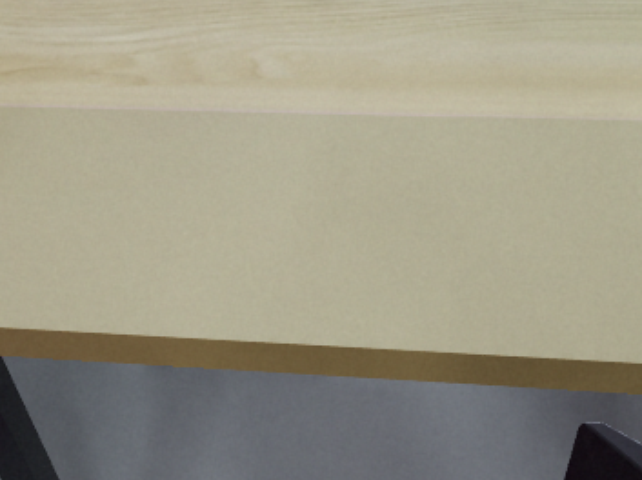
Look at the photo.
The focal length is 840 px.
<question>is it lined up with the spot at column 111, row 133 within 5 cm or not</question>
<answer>Nope</answer>
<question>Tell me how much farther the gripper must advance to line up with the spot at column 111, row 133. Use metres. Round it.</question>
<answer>Around 0.35 m</answer>
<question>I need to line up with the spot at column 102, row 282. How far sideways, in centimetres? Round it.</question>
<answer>Left by 6 cm</answer>
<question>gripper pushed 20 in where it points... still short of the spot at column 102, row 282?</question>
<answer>Nope</answer>
